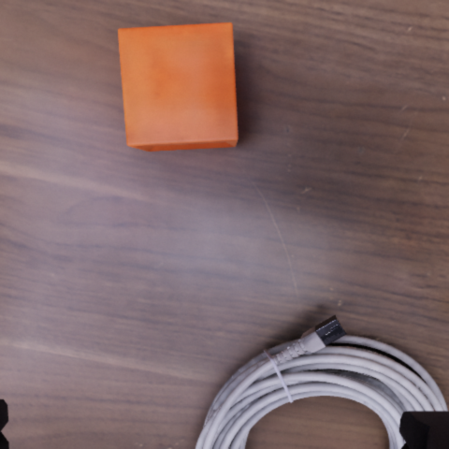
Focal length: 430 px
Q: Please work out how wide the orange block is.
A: About 5.3 centimeters
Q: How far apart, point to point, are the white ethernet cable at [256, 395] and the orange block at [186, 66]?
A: About 18.6 centimeters
